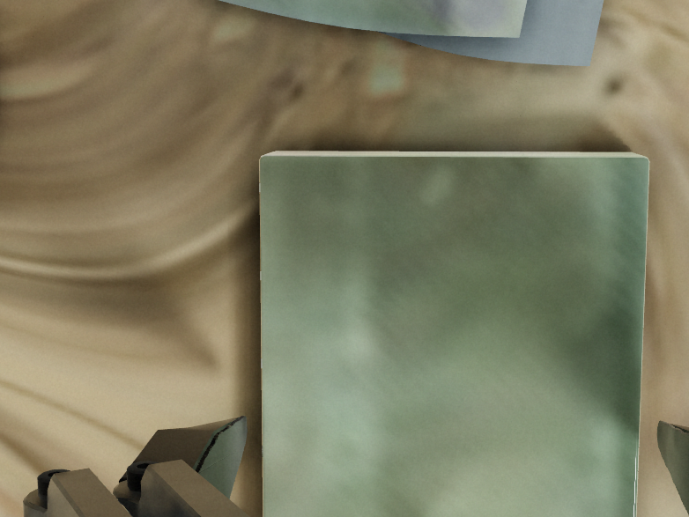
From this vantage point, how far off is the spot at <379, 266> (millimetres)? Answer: Close to 226 millimetres.
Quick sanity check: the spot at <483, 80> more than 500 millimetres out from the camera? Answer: no
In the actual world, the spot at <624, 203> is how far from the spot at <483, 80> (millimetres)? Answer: Somewhere around 42 millimetres.
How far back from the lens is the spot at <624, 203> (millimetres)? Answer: It's about 219 millimetres away.
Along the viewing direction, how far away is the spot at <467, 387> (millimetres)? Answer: I'd estimate 228 millimetres.
